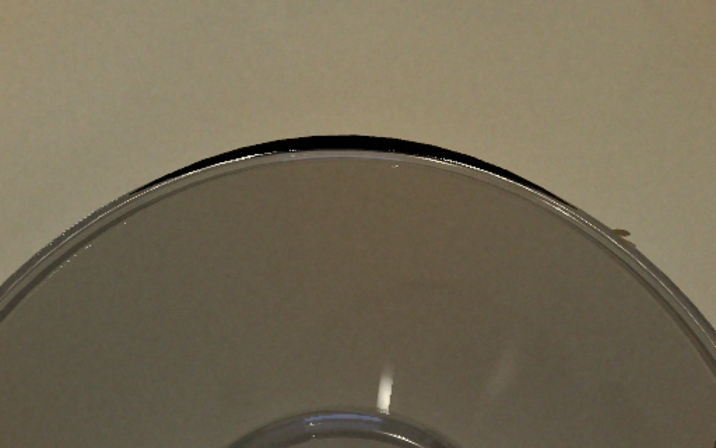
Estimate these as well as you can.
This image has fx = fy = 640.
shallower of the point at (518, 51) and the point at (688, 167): point at (688, 167)
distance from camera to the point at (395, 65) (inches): 8.9
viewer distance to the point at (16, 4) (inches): 9.7
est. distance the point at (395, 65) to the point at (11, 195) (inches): 5.1
